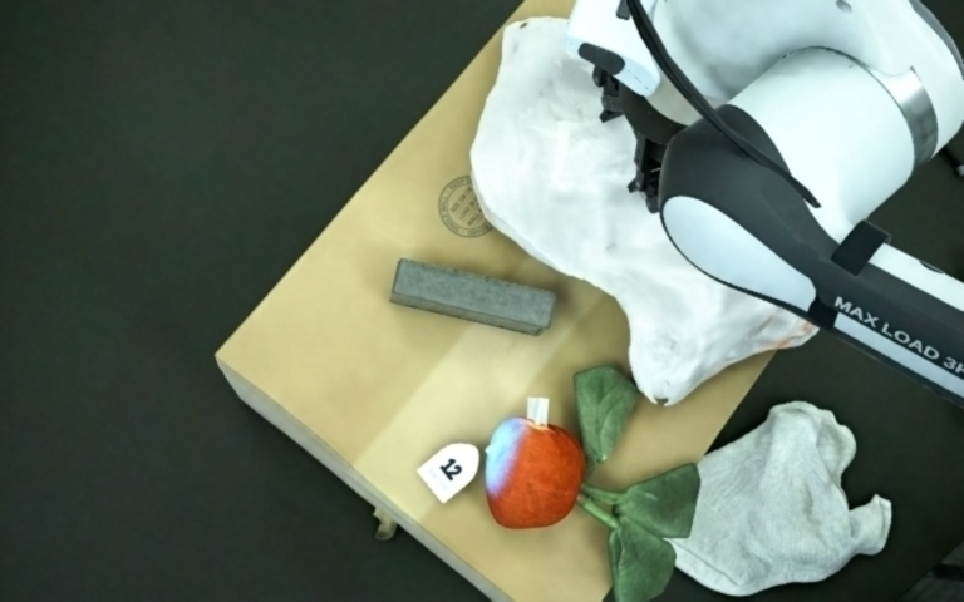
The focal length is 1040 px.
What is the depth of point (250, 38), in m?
1.143
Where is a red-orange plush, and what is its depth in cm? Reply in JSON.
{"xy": [545, 493], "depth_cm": 76.5}
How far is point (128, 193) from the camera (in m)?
1.090
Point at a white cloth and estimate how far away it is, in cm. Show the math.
Location: (760, 488)
Edges: (732, 442), (809, 581)
Span in the image = sqrt((809 - 732)**2 + (581 - 442)**2) = 159 px
True span ~ 16.4 cm
Depth = focal length * true span / span in the image = 1040 * 16.4 / 159 = 107.3 cm
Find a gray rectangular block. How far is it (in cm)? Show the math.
Location: (438, 297)
Edges: (394, 279), (552, 316)
Span in the image = sqrt((552 - 394)**2 + (316 - 279)**2) = 162 px
True span ~ 12.5 cm
Depth = focal length * true span / span in the image = 1040 * 12.5 / 162 = 80.2 cm
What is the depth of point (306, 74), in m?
1.144
